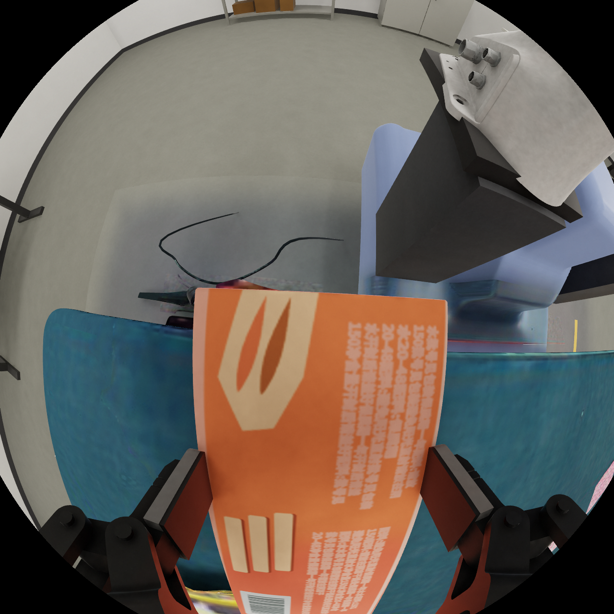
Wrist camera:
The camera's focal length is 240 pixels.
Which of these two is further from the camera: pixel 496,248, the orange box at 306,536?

pixel 496,248

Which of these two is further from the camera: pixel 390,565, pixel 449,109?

pixel 449,109

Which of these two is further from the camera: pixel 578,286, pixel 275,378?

pixel 578,286

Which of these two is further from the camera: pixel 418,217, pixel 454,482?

pixel 418,217

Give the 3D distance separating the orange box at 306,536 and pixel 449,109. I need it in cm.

about 29.1cm

